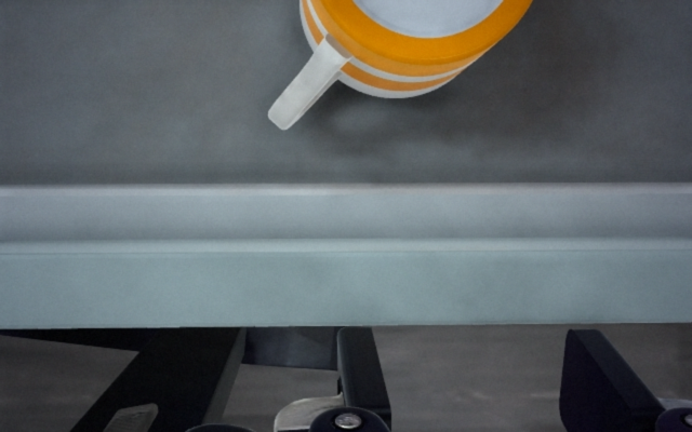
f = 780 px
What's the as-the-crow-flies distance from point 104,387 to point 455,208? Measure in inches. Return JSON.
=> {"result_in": 35.5}
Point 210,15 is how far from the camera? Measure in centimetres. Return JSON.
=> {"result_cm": 29.1}
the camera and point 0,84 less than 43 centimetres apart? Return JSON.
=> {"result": true}
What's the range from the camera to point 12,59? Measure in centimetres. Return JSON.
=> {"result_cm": 28.9}
